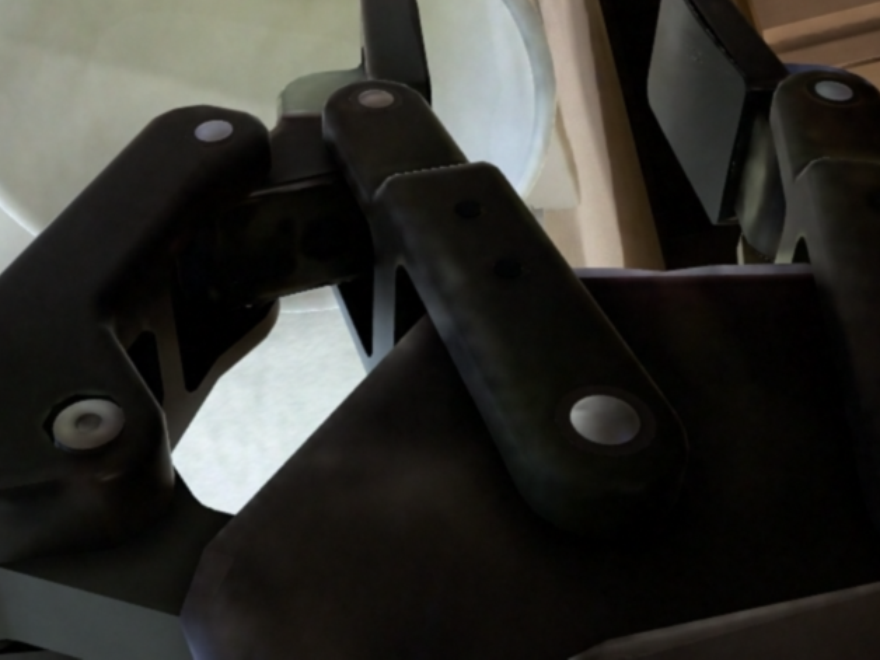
[request] Give the horizontal offset in the image from the fingertips to point (276, 370).
Options: 5 centimeters to the left | 5 centimeters to the right
[reply] 5 centimeters to the left
[request] how much further forward from the gripper tips to point (276, 370)
Options: 4 centimeters | 8 centimeters | 2 centimeters
[reply] 8 centimeters
